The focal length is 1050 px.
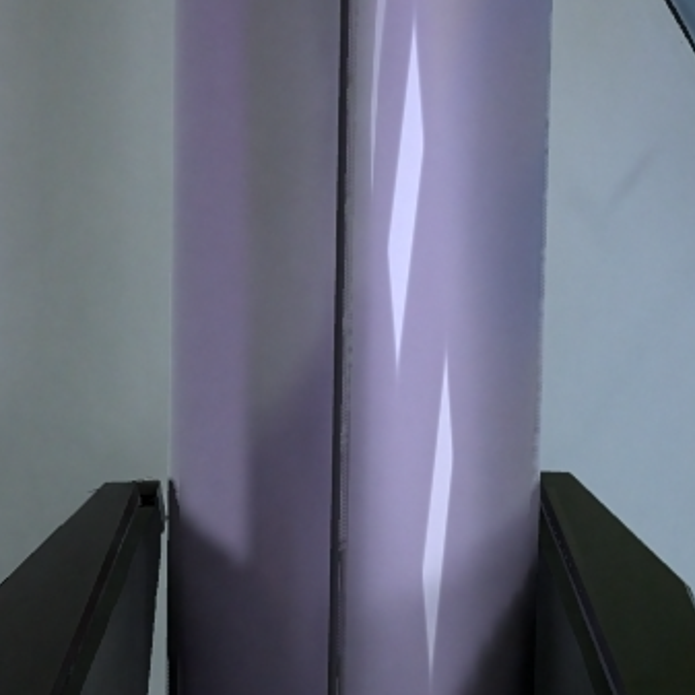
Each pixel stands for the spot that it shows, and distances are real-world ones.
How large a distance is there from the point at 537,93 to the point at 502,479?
27 mm

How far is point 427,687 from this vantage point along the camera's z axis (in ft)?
0.230

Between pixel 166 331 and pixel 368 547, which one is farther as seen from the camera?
pixel 166 331

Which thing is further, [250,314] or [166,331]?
[166,331]

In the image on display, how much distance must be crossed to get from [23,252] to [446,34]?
4.37 inches

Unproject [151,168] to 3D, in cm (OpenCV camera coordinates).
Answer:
(-3.3, -3.0, 17.3)

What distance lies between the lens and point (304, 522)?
0.069 metres

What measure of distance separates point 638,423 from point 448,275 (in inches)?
7.41

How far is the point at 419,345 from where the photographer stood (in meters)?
0.068

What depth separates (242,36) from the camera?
6.9 centimetres

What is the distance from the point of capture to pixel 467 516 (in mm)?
70

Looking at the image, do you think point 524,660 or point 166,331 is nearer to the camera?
point 524,660

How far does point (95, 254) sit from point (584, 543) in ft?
0.368

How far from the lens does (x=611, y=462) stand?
240mm

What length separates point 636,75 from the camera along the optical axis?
24.1 centimetres

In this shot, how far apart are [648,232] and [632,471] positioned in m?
0.056

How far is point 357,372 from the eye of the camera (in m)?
0.067

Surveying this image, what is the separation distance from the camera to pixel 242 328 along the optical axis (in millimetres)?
70

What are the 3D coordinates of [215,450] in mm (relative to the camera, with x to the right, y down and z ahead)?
(-9, 7, 72)

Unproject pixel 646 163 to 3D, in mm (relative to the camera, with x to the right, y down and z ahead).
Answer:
(71, -43, 244)
